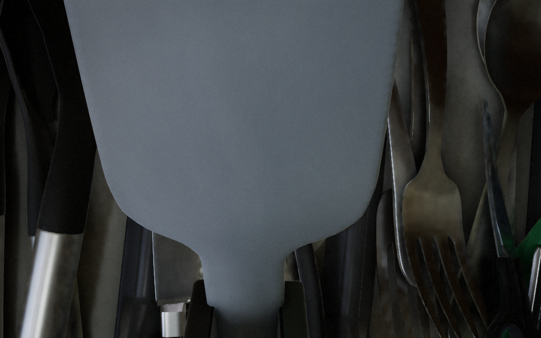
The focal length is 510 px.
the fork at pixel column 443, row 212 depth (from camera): 0.27m
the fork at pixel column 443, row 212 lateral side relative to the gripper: Right
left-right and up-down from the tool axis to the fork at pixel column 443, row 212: Right 0.10m and down 0.04m
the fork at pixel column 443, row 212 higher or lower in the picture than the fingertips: Higher
